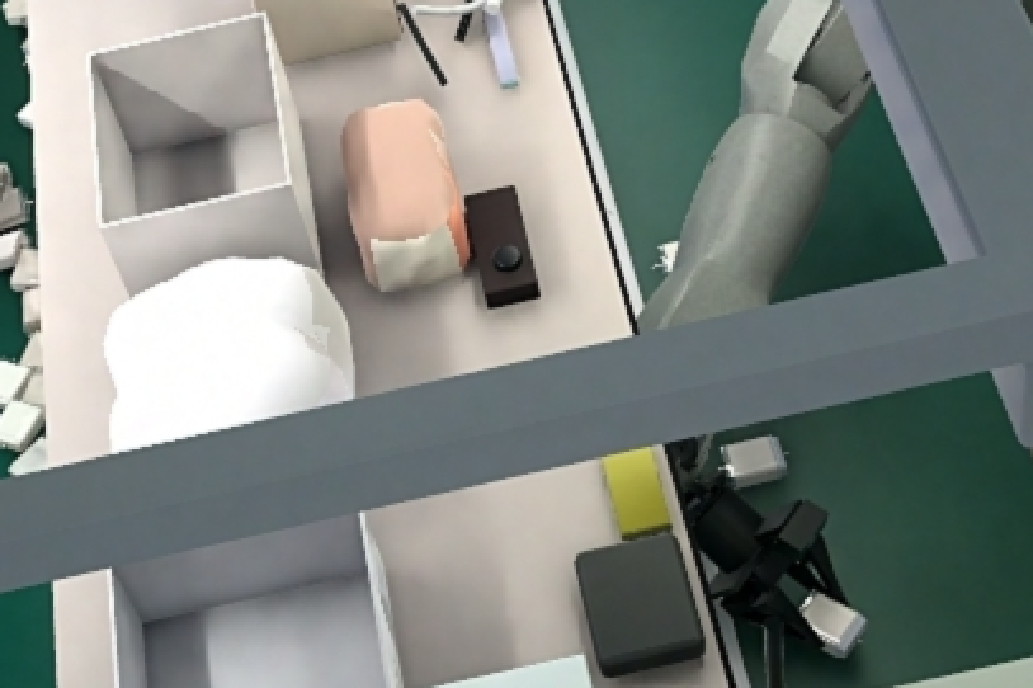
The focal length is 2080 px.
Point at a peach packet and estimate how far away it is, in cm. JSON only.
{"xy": [399, 211], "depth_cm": 150.4}
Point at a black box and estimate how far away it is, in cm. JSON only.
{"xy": [511, 257], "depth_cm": 151.0}
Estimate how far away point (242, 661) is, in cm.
137.2
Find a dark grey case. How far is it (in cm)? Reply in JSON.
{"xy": [628, 605], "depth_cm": 132.9}
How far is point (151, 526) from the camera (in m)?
0.777
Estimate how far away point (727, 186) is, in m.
1.770
